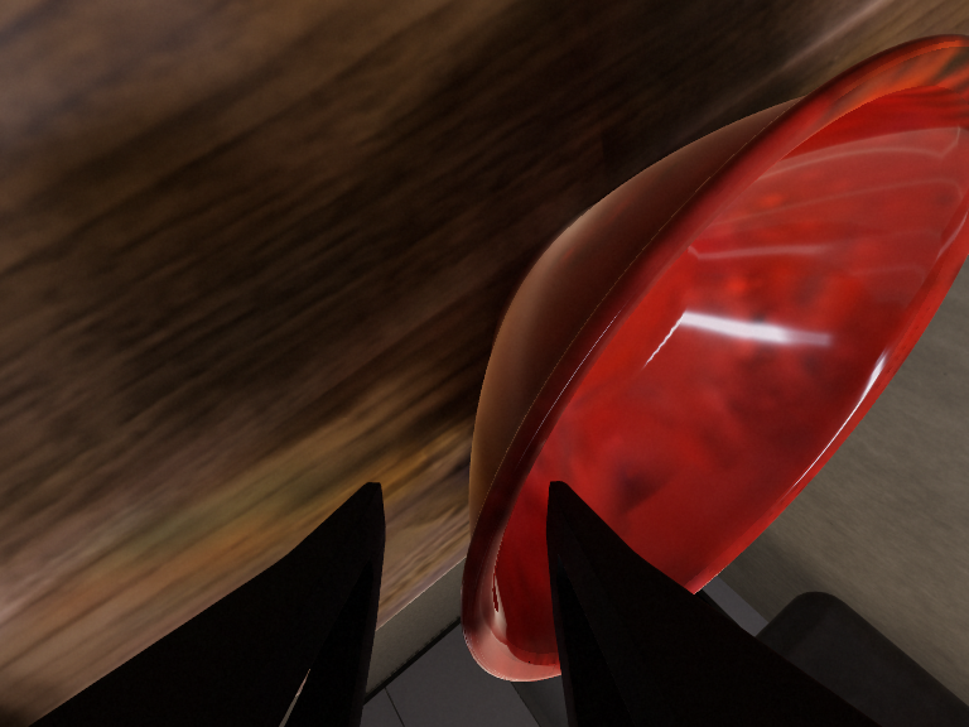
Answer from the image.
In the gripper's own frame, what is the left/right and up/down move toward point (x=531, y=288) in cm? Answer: Right 1 cm, up 4 cm
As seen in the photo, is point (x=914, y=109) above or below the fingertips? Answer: Above
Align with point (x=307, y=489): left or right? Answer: Left
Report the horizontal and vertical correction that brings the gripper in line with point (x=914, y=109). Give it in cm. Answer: Right 9 cm, up 7 cm
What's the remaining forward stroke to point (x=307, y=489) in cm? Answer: 2 cm
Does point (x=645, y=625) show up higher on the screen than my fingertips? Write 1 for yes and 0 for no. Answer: 0
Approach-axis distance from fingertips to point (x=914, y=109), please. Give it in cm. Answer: 3 cm
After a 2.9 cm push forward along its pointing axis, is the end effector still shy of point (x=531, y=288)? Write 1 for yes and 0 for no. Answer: 0
